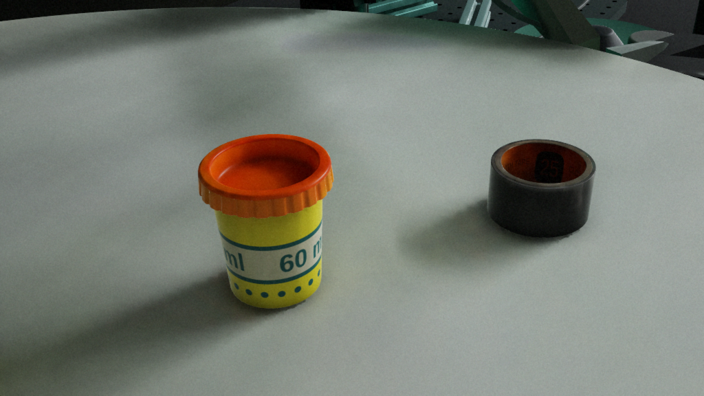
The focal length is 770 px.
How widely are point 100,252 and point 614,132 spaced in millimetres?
276

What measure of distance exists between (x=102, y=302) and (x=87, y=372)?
0.040 meters

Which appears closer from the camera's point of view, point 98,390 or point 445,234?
point 98,390

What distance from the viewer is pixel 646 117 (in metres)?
0.438

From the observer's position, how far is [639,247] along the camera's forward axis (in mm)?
330

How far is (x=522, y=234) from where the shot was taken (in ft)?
1.109

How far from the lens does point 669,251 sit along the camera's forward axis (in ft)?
1.071

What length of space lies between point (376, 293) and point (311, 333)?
34 mm

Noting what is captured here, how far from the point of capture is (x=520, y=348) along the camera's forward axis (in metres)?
0.278

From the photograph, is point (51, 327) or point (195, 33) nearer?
point (51, 327)

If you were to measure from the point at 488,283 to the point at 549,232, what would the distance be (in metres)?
0.044

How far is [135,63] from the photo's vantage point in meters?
0.534

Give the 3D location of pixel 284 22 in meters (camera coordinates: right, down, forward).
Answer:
(-0.053, -0.138, 0.603)

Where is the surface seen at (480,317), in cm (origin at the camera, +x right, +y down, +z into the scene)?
(4.9, 4.6, 29.3)

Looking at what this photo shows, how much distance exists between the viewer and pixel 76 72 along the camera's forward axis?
20.58 inches

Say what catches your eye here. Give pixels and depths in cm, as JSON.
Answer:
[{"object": "tape roll", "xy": [534, 184], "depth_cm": 32.6}]

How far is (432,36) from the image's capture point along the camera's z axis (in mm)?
565

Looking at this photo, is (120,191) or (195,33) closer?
(120,191)
